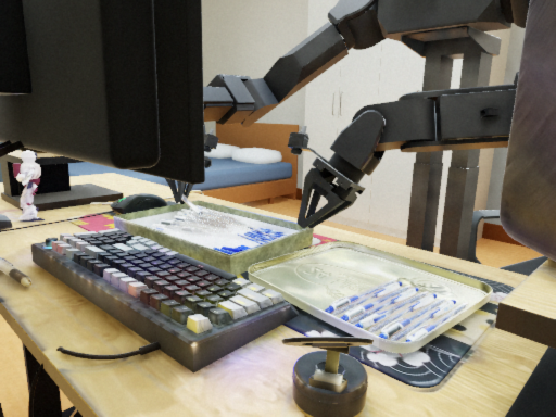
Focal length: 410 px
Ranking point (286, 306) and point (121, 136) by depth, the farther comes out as point (286, 306).
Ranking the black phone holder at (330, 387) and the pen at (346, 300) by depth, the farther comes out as the pen.
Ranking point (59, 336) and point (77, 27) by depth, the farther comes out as point (59, 336).
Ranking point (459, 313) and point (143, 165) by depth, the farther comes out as point (459, 313).
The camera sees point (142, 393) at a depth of 0.33 m.
